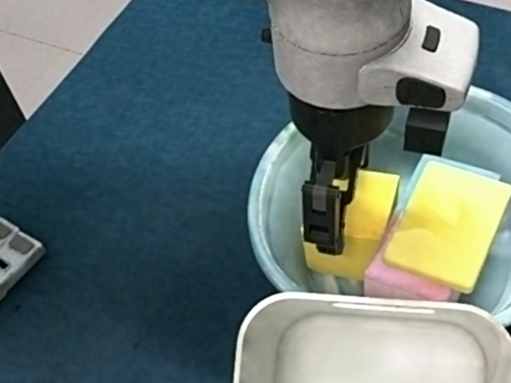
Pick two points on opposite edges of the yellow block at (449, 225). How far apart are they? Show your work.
Actual size ≈ 7.3 cm
Edges: (406, 208), (492, 243)
Size in the image = √((492 - 406)² + (243 - 208)²) = 93 px
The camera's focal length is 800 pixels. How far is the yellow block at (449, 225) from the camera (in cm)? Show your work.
Distance from the camera = focal length × actual size / size in the image = 800 × 7.3 / 93 = 62.8 cm
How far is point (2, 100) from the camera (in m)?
0.954
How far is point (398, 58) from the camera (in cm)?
48.4
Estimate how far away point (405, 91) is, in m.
0.494
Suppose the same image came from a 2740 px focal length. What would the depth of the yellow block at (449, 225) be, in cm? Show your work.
Distance from the camera = focal length × actual size / size in the image = 2740 × 7.3 / 93 = 215.1 cm
